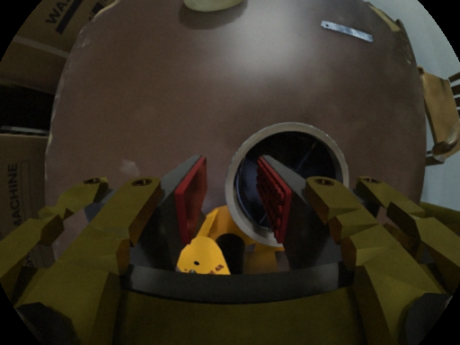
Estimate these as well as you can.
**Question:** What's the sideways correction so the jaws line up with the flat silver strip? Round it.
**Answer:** Should be 15 centimeters to the right.

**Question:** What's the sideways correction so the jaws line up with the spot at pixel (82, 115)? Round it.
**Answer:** Should be 26 centimeters to the left.

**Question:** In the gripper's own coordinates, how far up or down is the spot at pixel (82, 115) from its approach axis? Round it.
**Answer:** It's 7 centimeters up.

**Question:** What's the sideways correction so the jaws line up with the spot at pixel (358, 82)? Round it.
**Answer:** Should be 17 centimeters to the right.

